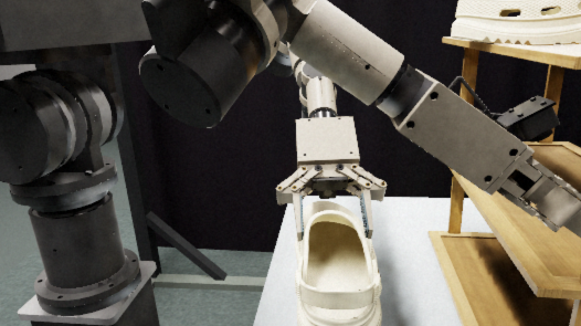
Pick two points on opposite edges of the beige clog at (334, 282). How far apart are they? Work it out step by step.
Real size ~ 8.6 cm
Edge pixels: (294, 282), (380, 282)
Apparent size = 380 - 294 = 86 px
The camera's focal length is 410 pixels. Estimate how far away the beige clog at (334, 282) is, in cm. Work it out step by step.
Depth = focal length * real size / apparent size = 410 * 8.6 / 86 = 41.0 cm
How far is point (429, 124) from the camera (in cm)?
27.2
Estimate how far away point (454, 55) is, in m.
1.578
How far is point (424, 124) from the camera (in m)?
0.273
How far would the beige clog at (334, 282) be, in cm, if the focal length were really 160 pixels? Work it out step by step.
Depth = focal length * real size / apparent size = 160 * 8.6 / 86 = 16.0 cm
